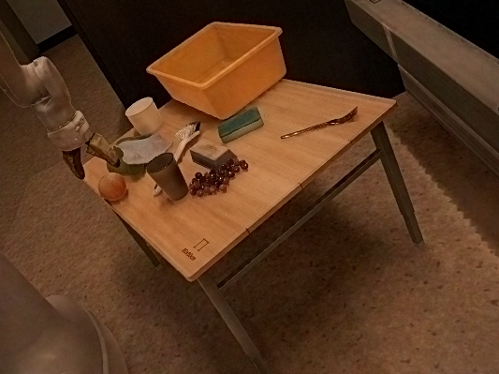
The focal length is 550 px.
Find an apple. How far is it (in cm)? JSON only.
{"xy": [110, 187], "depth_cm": 141.0}
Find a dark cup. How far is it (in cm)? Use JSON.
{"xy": [172, 175], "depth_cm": 125.8}
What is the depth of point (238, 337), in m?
1.230
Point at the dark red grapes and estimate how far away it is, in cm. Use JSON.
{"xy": [208, 178], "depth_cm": 125.7}
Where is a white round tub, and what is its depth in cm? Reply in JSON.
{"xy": [142, 116], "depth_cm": 164.6}
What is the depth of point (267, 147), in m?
1.297
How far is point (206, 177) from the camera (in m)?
1.305
